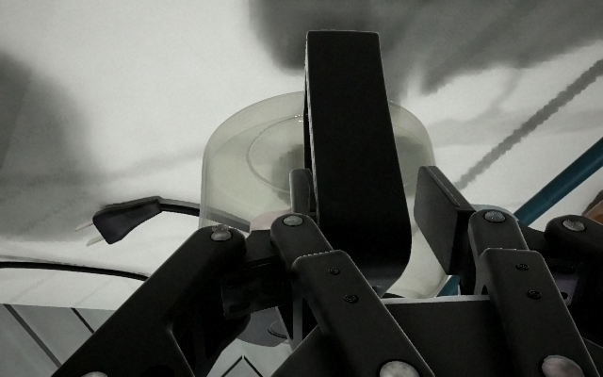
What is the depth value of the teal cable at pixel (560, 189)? 197 mm from the camera.
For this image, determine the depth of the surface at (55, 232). Close to 336 mm.
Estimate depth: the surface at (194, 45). The surface at (194, 45) sits about 189 mm away.
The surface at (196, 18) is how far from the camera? That's 177 mm.
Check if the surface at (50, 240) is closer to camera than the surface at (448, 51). No
